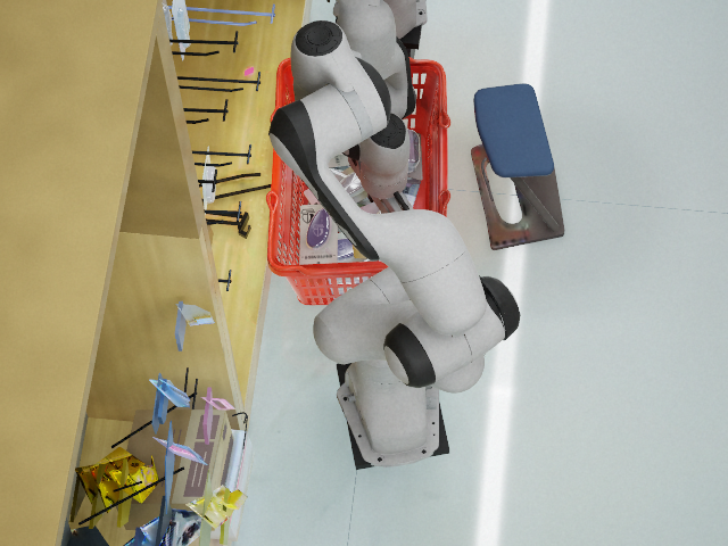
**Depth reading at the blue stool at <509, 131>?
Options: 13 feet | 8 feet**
13 feet

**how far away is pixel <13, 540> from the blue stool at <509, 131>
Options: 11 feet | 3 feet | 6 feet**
6 feet

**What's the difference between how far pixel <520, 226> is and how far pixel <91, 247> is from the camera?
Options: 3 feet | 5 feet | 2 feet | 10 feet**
5 feet

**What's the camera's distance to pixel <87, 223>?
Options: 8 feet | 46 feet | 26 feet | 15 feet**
8 feet

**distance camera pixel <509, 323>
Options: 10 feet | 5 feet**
10 feet

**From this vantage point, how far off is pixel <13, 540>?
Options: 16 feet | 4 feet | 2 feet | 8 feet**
8 feet

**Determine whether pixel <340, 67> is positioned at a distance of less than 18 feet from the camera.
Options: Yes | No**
Yes

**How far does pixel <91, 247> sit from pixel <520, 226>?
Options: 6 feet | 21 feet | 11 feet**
6 feet

